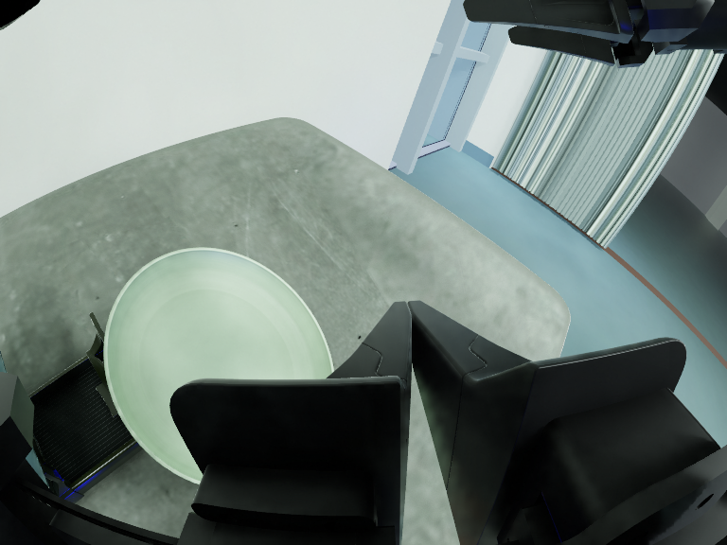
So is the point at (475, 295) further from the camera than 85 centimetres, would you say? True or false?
False.
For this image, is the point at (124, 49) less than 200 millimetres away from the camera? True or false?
False.
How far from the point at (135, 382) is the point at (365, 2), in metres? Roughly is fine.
My estimate is 0.92 metres.
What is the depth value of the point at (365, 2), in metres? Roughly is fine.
Its depth is about 0.70 metres.
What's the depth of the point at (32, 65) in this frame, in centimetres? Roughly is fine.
Somewhere near 27 centimetres.
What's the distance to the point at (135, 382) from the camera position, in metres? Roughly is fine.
Maybe 0.20 metres.
